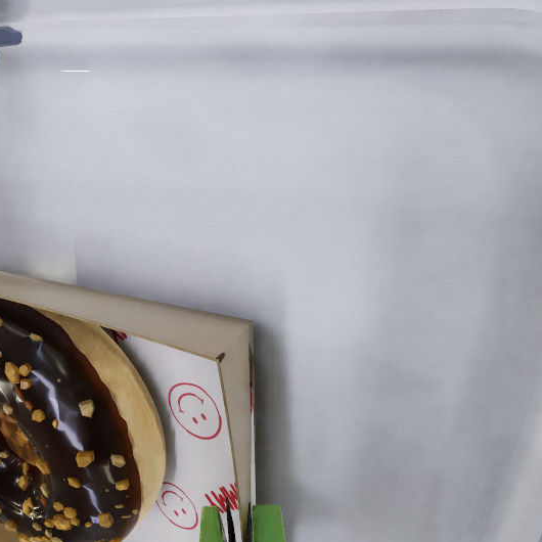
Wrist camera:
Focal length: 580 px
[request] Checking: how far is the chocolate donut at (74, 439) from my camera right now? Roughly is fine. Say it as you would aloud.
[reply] fourteen centimetres
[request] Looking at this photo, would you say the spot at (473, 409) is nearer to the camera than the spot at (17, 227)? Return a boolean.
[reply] true
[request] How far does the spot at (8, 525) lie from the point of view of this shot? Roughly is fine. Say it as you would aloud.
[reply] seventeen centimetres
